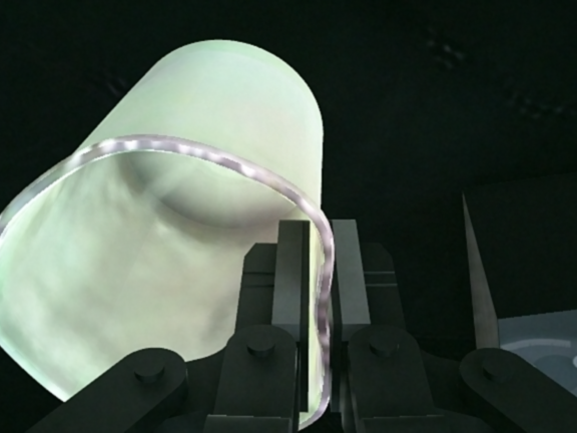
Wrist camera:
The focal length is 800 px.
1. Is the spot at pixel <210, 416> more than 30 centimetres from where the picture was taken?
No.
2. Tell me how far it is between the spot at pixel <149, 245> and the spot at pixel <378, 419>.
11.4 centimetres.
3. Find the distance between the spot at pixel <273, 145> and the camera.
15.5 centimetres.
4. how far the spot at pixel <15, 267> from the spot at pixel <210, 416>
7.0 centimetres.
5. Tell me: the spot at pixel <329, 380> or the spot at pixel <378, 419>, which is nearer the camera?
The spot at pixel <378, 419>.
